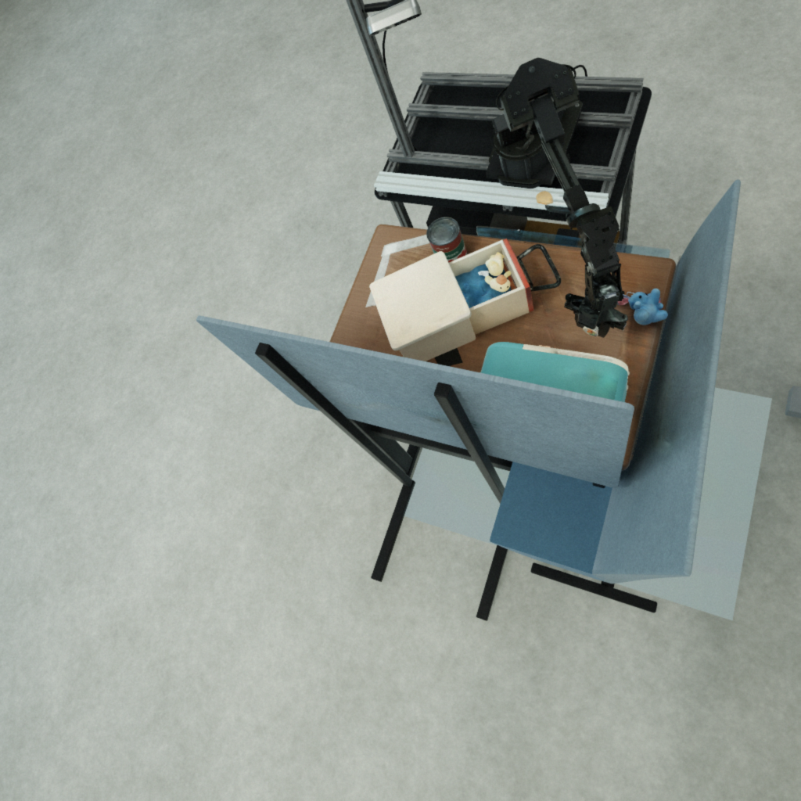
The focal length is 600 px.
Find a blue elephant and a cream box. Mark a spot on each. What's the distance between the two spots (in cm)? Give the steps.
Blue elephant: pixel (645, 314), depth ≈ 99.1 cm
Cream box: pixel (418, 327), depth ≈ 103.8 cm
Gap in the image plane ≈ 37.4 cm
Depth gap = 103.8 - 99.1 = 4.7 cm
Total distance = sqrt(gap in the image plane^2 + depth gap^2) = sqrt(37.4^2 + 4.7^2) = 37.7 cm
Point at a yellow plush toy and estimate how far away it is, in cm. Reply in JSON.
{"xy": [501, 284], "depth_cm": 105.4}
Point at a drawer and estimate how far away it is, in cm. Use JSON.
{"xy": [504, 304], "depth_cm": 105.6}
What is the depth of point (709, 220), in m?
1.006
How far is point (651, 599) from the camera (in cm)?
146.4
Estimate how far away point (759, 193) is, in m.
1.772
